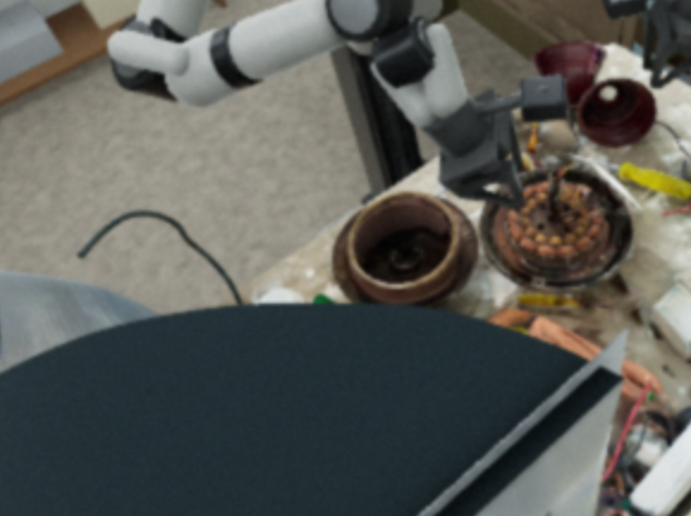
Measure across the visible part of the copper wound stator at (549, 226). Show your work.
True size ≈ 12.9 cm
Edge pixels: (513, 248), (597, 198)
Size in the image = √((597 - 513)² + (248 - 198)²) = 98 px
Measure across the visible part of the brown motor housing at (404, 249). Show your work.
True size ≈ 19.7 cm
Edge pixels: (332, 249), (477, 249)
Size in the image = 477 - 332 = 145 px
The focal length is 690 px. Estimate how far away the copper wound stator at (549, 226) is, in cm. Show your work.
Depth = focal length · true size / size in the image = 690 · 12.9 / 98 = 90.8 cm
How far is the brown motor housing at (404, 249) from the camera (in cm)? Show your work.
Depth = focal length · true size / size in the image = 690 · 19.7 / 145 = 93.7 cm
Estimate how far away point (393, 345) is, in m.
0.331
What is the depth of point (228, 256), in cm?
198.9
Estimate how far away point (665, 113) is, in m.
1.063
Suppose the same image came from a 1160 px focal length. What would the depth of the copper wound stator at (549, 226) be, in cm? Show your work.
Depth = focal length · true size / size in the image = 1160 · 12.9 / 98 = 152.7 cm
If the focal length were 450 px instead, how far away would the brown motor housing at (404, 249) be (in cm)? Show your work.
Depth = focal length · true size / size in the image = 450 · 19.7 / 145 = 61.1 cm
